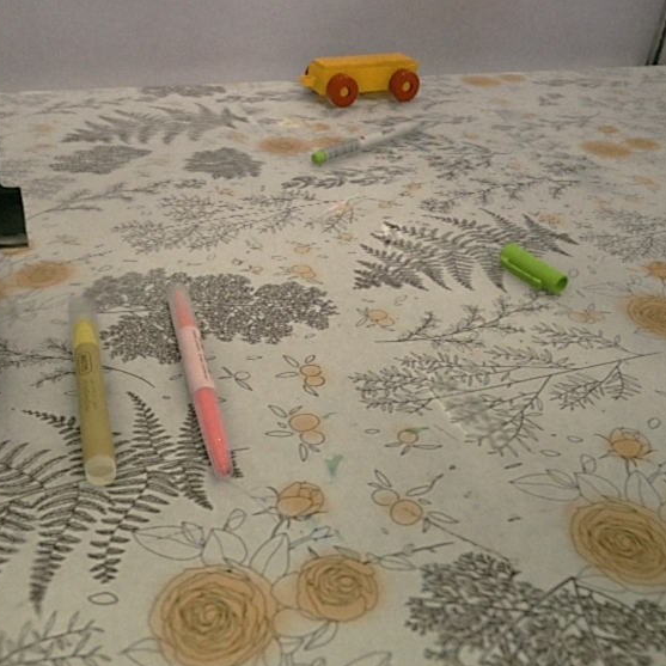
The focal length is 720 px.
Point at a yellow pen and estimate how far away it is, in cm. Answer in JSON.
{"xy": [99, 460], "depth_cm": 26.4}
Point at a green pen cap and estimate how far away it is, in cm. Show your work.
Position in the image: (521, 264)
Endpoints: (501, 251), (563, 289)
Apparent span = sqrt((563 - 501)^2 + (289 - 251)^2) = 73 px
Actual span ≈ 4.2 cm
Distance from the camera = focal length * actual span / apparent span = 720 * 4.2 / 73 = 41.4 cm
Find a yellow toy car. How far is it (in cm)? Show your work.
Position in the image: (378, 75)
Endpoints: (303, 84), (418, 76)
Apparent span = sqrt((418 - 303)^2 + (84 - 76)^2) = 115 px
Actual span ≈ 10.6 cm
Distance from the camera = focal length * actual span / apparent span = 720 * 10.6 / 115 = 66.4 cm
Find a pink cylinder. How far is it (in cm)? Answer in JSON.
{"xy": [184, 317], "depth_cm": 34.4}
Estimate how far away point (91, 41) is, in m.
0.687
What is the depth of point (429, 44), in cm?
77.5
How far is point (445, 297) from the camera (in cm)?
39.0
